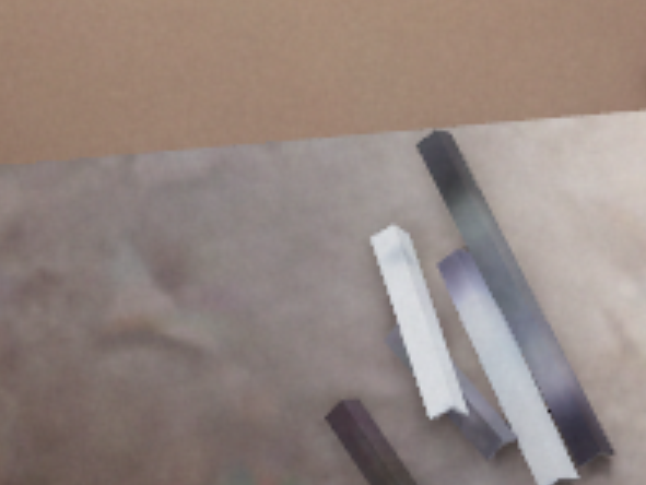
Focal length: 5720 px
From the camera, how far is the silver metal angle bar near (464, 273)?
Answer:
~4.54 metres.
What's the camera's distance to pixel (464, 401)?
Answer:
~4.48 metres.
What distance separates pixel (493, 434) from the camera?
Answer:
~4.47 metres.
